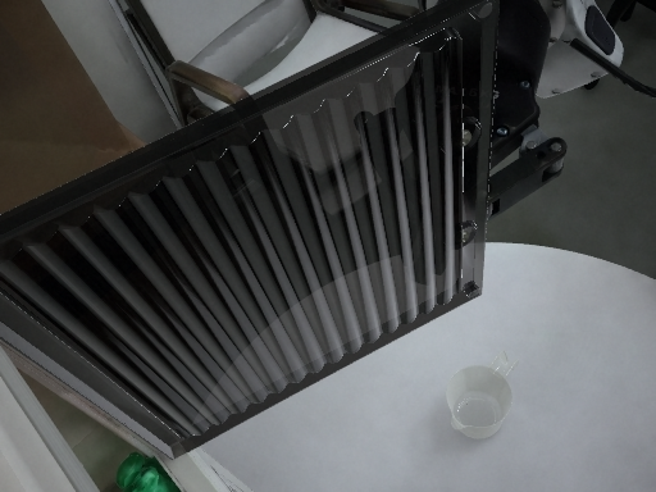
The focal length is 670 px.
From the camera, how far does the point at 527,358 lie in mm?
945

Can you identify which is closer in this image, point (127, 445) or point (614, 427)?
point (127, 445)

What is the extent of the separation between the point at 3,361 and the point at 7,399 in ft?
0.089

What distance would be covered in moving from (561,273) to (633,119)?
4.160 ft

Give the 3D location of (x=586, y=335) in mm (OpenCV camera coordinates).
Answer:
(368, 127, 948)

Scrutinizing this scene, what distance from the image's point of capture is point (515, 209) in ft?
6.384

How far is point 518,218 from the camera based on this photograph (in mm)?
1929

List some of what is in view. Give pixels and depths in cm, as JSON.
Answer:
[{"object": "clear jug", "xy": [484, 413], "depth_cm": 91.2}]

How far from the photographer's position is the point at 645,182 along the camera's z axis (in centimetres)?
192.1

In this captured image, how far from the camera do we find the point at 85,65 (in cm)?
147.0

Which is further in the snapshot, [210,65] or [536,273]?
[210,65]

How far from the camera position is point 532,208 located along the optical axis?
1939 mm

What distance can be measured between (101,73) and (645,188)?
58.91 inches

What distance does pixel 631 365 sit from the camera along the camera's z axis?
91.5 cm

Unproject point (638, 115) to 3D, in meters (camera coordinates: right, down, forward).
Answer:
(0.956, -0.400, 2.048)

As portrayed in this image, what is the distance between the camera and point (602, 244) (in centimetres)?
184.2

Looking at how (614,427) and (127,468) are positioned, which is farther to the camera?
(614,427)

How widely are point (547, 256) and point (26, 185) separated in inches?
34.32
